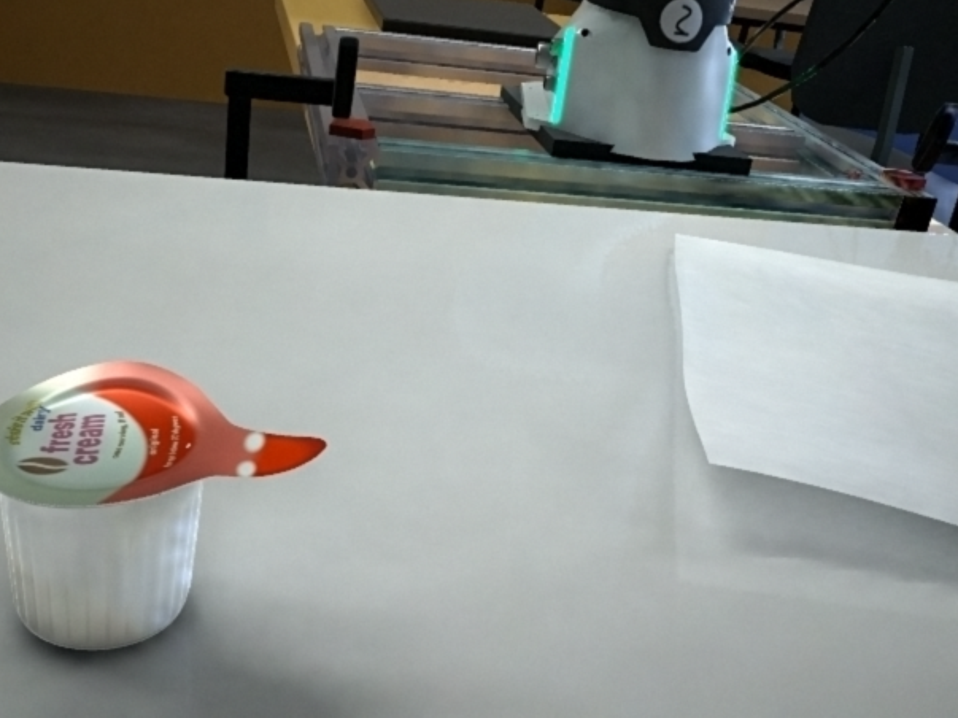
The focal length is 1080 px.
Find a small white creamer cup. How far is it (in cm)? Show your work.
Location: (75, 523)
Opposite edges: (12, 592), (196, 386)
Apparent size = √((196 - 12)² + (592 - 386)²) = 276 px
Physical size ≈ 3.8 cm
Depth = focal length · physical size / apparent size = 1080 · 3.8 / 276 = 14.9 cm
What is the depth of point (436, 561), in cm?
18.3
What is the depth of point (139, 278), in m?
0.275
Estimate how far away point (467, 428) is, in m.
0.227
